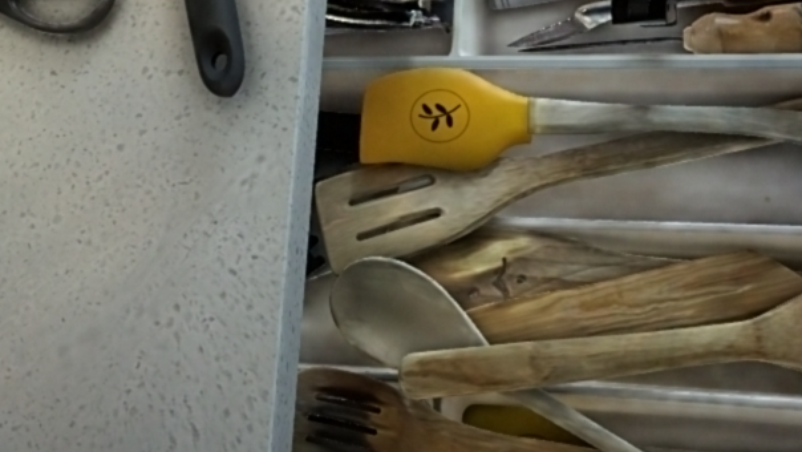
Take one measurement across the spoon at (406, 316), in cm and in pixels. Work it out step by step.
Physical span ≈ 5.5 cm
Edge pixels: (367, 356), (439, 284)
Span in pixels = sqrt((439 - 367)^2 + (356 - 284)^2) = 102 px
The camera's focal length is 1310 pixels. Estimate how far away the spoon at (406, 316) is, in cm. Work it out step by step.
Distance = focal length * physical span / span in pixels = 1310 * 5.5 / 102 = 70.6 cm
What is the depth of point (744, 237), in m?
0.71
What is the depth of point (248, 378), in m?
0.65
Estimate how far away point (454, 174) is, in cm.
75.4
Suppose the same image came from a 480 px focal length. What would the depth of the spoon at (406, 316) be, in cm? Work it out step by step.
Distance = focal length * physical span / span in pixels = 480 * 5.5 / 102 = 25.9 cm
